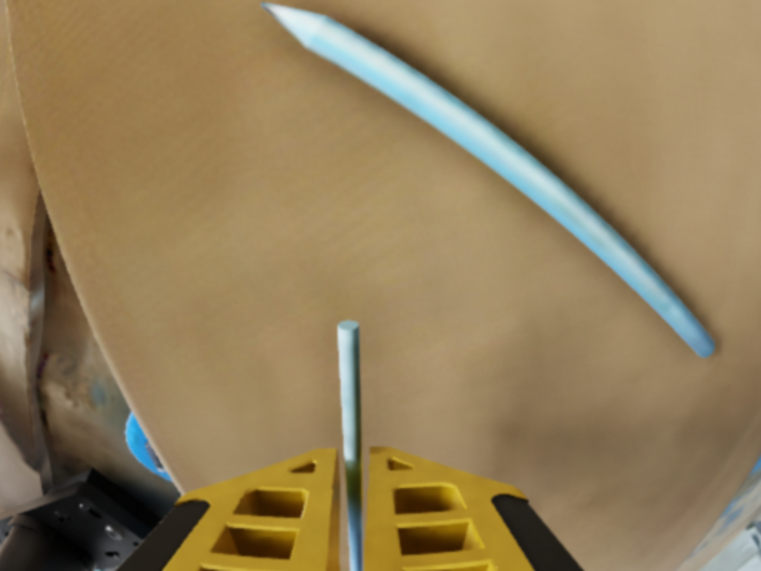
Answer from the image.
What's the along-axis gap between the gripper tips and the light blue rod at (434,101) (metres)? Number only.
0.009
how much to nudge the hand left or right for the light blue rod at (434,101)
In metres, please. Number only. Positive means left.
-0.013
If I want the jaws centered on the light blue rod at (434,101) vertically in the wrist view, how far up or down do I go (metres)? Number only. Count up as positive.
0.075
